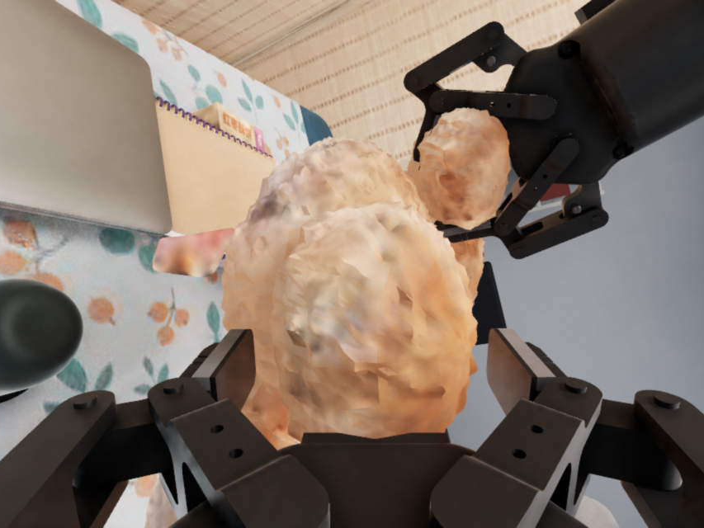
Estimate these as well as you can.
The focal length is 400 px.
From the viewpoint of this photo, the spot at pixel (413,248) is 0.11 metres away.
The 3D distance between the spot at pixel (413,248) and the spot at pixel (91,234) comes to 0.37 metres.
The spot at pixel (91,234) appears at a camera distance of 0.38 metres.
